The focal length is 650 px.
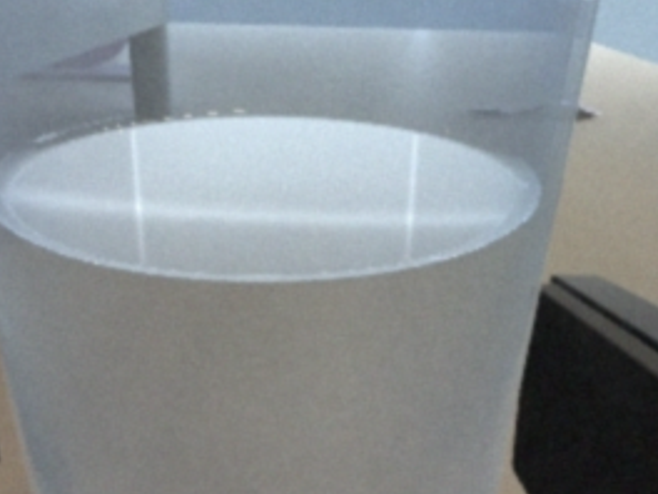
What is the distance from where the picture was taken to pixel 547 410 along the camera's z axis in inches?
3.08

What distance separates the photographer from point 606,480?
6.3 centimetres

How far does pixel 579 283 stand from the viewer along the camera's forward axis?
3.23 inches

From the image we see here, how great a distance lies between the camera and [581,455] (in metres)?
0.07

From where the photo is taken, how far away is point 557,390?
2.97 inches

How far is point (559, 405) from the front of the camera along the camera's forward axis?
7.5 centimetres

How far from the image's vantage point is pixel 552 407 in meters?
0.08

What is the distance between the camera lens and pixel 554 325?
0.08 meters

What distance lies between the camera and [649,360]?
58 mm
